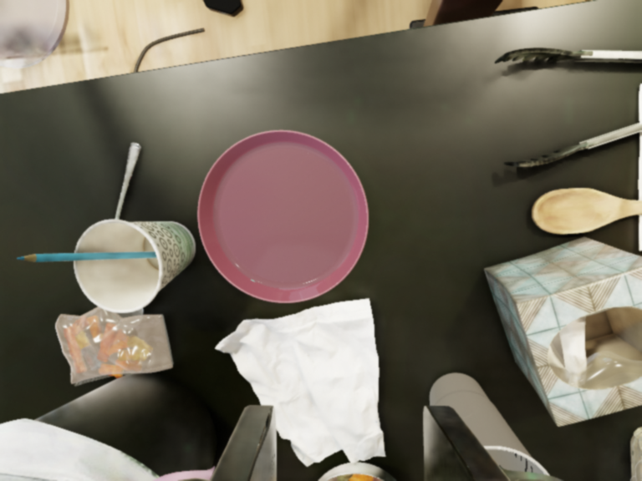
Between the tissue box @ (597,279) and the blue pencil @ (112,255), which is further from where the shot was taken?
Answer: the blue pencil
Between the brown wooden spoon @ (586,207) and the clear plastic package @ (106,346), which is further from where the shot was taken?
Answer: the clear plastic package
Between pixel (315,381) and pixel (542,347), which is further from where the shot was taken?
Answer: pixel (315,381)
